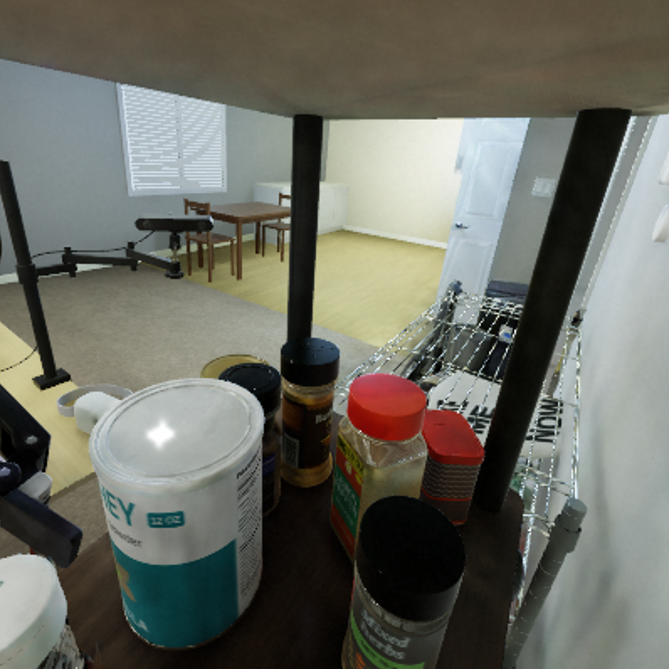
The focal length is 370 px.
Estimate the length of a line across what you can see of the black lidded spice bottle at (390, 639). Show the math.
Real size ≈ 5.5 cm
Edges: (346, 633), (440, 647)
Apparent size = sqrt((440 - 346)^2 + (647 - 633)^2) = 95 px
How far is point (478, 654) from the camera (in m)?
0.248
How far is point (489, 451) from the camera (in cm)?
33.6
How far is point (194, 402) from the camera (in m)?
0.260
